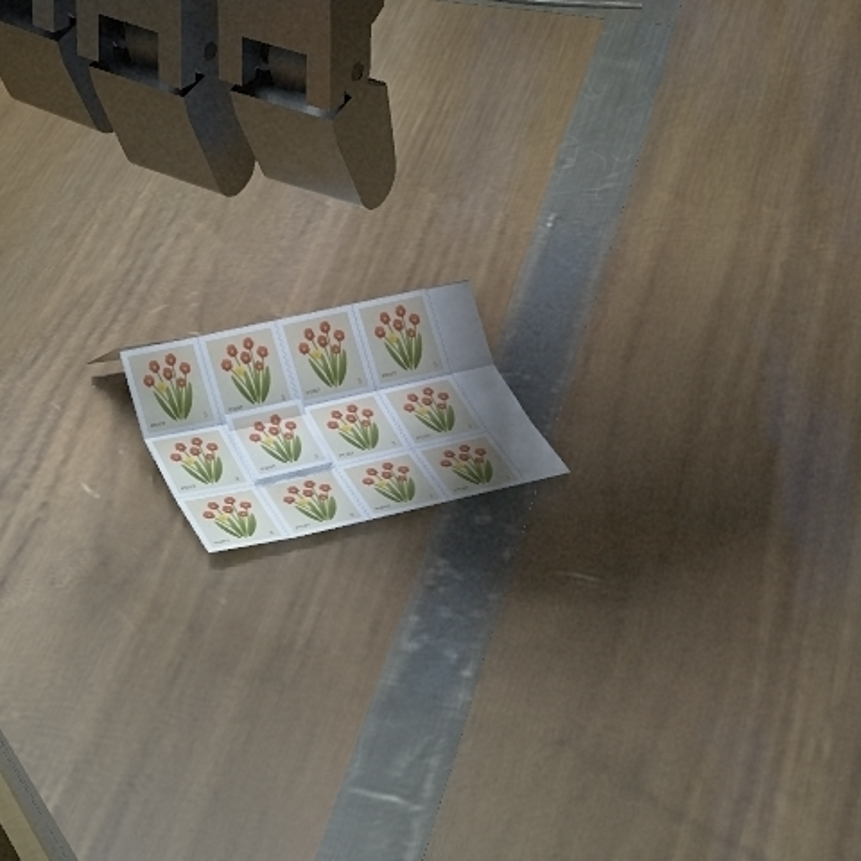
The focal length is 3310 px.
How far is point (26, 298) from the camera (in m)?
0.945
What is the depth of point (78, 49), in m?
0.781
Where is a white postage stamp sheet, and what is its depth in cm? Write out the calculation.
Position in the image: (391, 359)
Edge pixels: (150, 453), (507, 383)
Span in pixels = sqrt((507 - 150)^2 + (453 - 383)^2) = 364 px
True span: about 10.1 cm
Depth = focal length * true span / span in pixels = 3310 * 10.1 / 364 = 91.8 cm
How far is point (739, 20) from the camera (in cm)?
110.6
